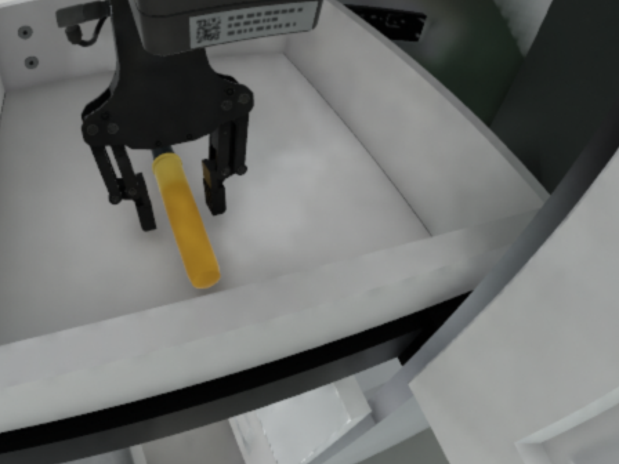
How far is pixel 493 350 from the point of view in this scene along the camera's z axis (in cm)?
12.1

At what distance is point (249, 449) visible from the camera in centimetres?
54.6

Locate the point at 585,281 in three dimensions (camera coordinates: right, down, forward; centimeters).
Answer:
(6.8, 1.1, 8.9)

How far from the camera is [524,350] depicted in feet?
0.360

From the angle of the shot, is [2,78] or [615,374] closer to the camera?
[615,374]

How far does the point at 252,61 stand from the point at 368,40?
0.499 ft

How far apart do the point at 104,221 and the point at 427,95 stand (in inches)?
8.85

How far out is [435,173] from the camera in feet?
0.915

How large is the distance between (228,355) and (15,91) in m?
0.357

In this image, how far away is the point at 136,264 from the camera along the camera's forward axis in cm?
22.8

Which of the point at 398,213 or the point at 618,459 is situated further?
the point at 398,213

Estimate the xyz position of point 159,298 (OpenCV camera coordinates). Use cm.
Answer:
(-8.1, 3.6, 21.7)

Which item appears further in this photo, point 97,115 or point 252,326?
point 97,115

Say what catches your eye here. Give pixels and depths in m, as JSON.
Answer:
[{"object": "yellow screwdriver", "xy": [189, 225], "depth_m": 0.230}]

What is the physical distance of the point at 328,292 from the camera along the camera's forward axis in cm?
13.7

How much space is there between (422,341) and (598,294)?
10.8 cm

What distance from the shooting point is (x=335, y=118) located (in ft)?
1.213

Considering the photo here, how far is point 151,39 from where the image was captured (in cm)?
7.7
